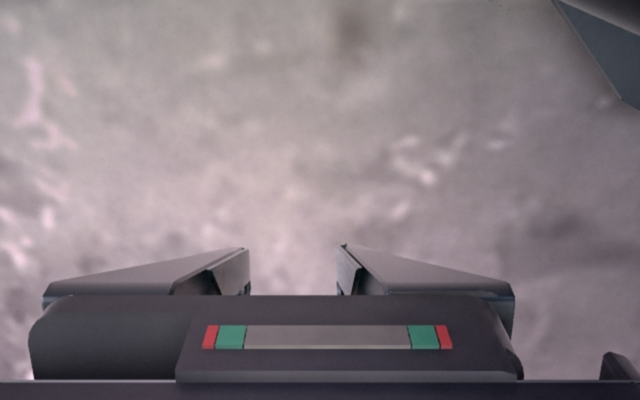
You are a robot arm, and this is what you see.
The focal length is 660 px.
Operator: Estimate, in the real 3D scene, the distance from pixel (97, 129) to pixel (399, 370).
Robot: 143mm
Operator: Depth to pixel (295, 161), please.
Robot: 198mm
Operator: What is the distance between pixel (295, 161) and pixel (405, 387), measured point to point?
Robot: 122mm
